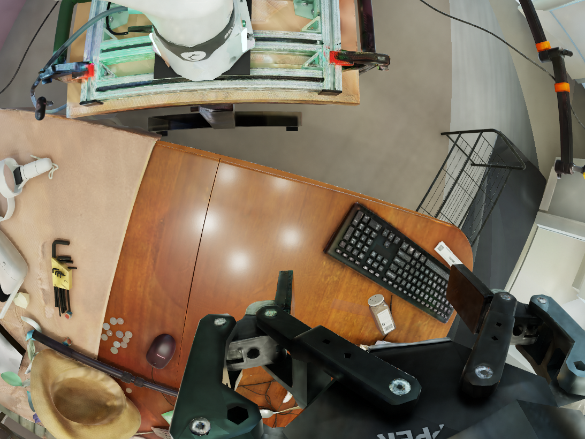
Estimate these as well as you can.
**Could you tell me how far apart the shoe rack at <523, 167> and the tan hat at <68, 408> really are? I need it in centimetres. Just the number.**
199.3

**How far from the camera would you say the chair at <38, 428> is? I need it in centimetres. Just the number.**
98.5

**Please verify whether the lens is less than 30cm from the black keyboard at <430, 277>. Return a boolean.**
False

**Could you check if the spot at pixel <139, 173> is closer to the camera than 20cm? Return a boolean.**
False

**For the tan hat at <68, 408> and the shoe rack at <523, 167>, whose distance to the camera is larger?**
shoe rack

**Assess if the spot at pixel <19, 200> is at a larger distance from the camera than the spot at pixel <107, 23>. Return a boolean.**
True

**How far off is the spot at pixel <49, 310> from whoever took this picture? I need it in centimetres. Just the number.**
60.3

